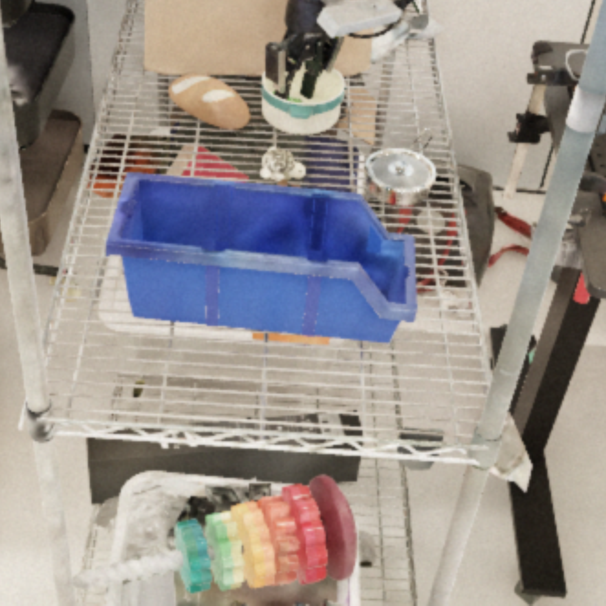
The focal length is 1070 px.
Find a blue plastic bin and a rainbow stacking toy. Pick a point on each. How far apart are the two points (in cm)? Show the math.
Blue plastic bin: pixel (315, 286), depth ≈ 122.5 cm
Rainbow stacking toy: pixel (282, 537), depth ≈ 151.8 cm
Gap in the image plane ≈ 35.9 cm
Depth gap = 151.8 − 122.5 = 29.3 cm
Total distance = √(gap in the image plane² + depth gap²) = √(35.9² + 29.3²) = 46.3 cm
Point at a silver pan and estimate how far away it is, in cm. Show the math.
Pixel: (392, 196)
Edge pixels: (368, 188), (426, 197)
Span in pixels = √((426 − 368)² + (197 − 188)²) = 59 px
Real span ≈ 8.1 cm
Distance = focal length × real span ÷ span in pixels = 1070 × 8.1 ÷ 59 = 146.9 cm
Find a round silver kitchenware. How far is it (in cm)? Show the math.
Pixel: (392, 174)
Edge pixels: (366, 170), (435, 170)
Span in pixels = 435 − 366 = 69 px
Real span ≈ 9.8 cm
Distance = focal length × real span ÷ span in pixels = 1070 × 9.8 ÷ 69 = 152.0 cm
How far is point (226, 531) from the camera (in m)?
1.511
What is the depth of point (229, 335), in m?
1.877
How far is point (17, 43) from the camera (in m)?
2.249
